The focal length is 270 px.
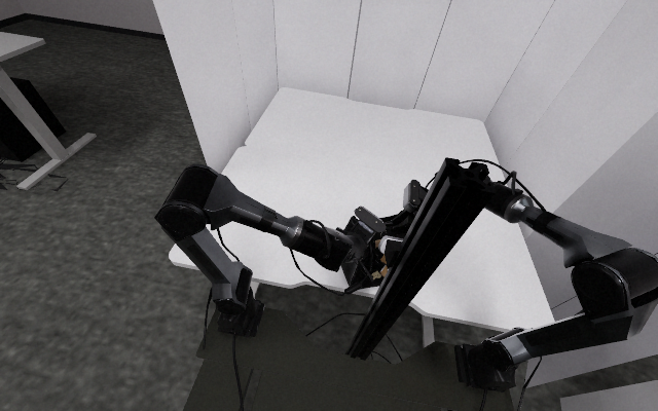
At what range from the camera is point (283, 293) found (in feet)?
5.134

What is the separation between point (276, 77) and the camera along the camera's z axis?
1.592m

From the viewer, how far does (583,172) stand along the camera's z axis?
34.27 inches

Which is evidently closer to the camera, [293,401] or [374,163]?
[293,401]

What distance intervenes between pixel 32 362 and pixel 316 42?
2041 mm

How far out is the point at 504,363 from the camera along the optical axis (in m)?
0.546

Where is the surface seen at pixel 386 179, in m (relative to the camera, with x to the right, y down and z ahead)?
(0.243, -0.111, 1.166)

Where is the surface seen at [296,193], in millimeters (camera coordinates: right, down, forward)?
(-126, -46, 1066)

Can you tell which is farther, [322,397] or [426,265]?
[322,397]

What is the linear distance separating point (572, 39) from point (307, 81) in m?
1.191

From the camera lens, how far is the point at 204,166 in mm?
426

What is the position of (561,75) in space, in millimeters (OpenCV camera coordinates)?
(896, -501, 1056)

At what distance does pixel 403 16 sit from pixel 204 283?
173.3 centimetres

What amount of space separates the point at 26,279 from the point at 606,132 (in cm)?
263.1

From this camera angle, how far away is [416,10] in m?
1.279

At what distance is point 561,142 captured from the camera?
0.974 metres

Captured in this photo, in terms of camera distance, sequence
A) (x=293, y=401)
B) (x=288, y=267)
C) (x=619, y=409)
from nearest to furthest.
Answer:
(x=293, y=401) < (x=288, y=267) < (x=619, y=409)

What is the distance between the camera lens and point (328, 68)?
1.534m

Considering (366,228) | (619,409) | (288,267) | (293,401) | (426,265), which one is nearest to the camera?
(426,265)

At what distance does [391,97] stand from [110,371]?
1.975 meters

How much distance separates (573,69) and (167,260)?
2132 millimetres

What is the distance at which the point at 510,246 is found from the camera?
986 mm

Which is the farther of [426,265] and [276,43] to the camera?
[276,43]
